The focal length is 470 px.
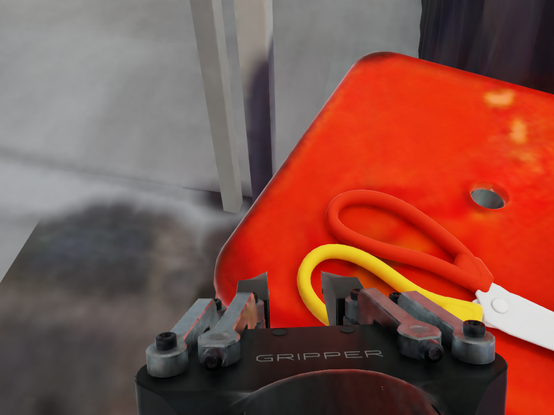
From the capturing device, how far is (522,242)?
0.281 m

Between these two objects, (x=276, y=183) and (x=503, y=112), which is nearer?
(x=276, y=183)

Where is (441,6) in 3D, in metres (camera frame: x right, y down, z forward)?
(0.296, -0.362, 0.840)

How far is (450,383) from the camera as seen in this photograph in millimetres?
107

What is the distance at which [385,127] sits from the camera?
1.131 ft

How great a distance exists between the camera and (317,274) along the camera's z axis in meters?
0.269

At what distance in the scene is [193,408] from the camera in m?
0.103

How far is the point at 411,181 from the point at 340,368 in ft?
0.714

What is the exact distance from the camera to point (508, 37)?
0.480m

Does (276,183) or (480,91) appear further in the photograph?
(480,91)

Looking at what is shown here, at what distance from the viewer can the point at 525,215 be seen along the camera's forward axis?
11.56 inches

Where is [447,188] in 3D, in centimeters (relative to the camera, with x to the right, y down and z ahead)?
(11.3, -1.3, 30.8)

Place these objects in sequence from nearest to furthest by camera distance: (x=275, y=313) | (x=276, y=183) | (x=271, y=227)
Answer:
(x=275, y=313) < (x=271, y=227) < (x=276, y=183)

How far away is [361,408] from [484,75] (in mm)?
562

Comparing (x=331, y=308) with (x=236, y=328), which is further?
(x=331, y=308)

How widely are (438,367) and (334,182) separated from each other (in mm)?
206

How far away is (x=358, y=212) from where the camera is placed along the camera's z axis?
0.296 metres

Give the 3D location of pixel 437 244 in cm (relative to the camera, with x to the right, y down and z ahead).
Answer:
(9.7, 2.2, 28.1)

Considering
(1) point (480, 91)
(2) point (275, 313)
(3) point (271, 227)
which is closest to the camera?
(2) point (275, 313)

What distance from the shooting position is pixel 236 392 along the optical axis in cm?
10.5

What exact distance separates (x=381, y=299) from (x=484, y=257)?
15.9 cm

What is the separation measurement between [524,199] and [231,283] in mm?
195

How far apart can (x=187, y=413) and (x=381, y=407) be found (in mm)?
46
